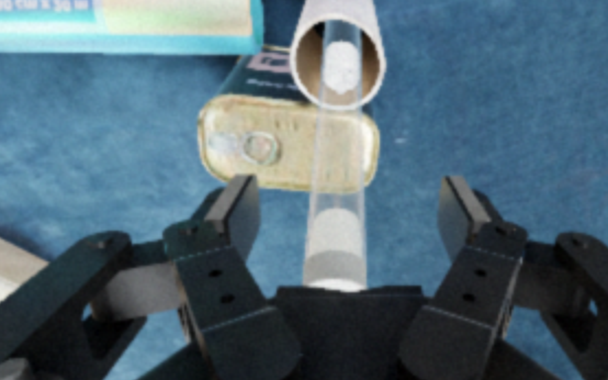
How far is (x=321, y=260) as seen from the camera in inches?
5.34

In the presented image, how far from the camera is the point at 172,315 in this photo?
0.468 meters

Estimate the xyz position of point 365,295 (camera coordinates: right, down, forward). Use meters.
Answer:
(0.014, 0.022, 0.089)

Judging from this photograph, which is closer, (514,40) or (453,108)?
(514,40)

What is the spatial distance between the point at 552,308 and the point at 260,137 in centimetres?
16.9

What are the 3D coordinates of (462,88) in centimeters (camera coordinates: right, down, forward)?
(11.8, -7.4, 29.9)

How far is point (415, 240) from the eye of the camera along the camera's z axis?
0.384 meters

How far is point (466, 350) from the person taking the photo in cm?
6.1

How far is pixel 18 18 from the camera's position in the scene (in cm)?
26.5

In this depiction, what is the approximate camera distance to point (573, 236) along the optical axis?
0.099m

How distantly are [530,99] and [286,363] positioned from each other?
306 millimetres

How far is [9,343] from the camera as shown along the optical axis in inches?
3.24

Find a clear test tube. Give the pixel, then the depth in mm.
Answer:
(339, 157), 164 mm

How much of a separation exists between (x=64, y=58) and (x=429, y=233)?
30.7 cm

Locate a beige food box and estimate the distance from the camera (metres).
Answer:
(20,262), 0.415 metres

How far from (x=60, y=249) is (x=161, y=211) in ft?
0.347

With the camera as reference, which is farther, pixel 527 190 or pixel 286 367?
pixel 527 190

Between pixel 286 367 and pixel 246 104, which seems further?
pixel 246 104

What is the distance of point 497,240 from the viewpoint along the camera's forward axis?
0.102 meters
